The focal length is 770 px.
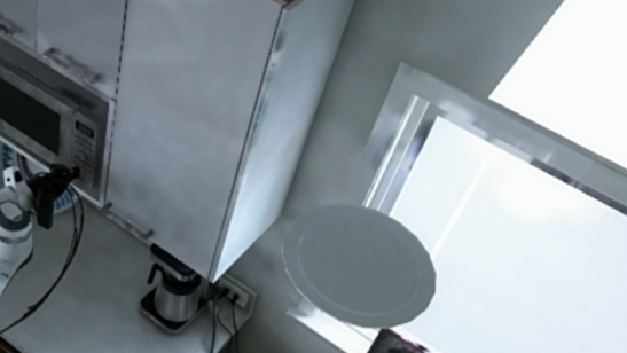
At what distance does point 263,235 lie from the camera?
8.347ft

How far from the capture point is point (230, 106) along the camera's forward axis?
5.914 ft

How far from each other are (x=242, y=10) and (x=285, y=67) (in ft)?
0.57

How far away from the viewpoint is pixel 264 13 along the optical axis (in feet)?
5.33

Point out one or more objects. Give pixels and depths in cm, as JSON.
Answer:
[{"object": "cabinet door", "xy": [181, 149], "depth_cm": 196.5}]

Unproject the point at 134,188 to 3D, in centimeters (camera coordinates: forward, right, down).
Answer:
(214.7, -50.9, 3.4)

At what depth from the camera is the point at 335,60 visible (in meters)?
2.06

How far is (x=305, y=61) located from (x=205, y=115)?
27.1 centimetres

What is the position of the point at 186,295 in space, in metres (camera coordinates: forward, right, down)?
(2.521, -0.424, 0.393)

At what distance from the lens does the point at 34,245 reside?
8.895 feet

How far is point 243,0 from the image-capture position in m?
1.63

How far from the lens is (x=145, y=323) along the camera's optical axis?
2.61 m

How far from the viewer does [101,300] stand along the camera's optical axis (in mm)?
2623
